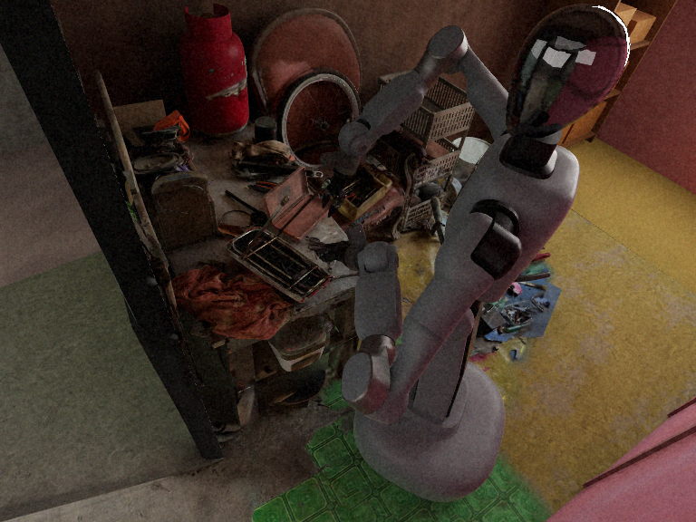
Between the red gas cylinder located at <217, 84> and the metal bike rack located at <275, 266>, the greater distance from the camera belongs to the red gas cylinder.
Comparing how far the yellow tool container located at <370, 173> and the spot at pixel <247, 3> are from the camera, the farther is the yellow tool container located at <370, 173>.
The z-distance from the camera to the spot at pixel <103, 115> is 1.87 m.
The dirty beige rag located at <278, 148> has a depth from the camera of 1.84 m.
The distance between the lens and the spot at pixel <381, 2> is 2.18 m.
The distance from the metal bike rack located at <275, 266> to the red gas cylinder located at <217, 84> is 0.86 m.
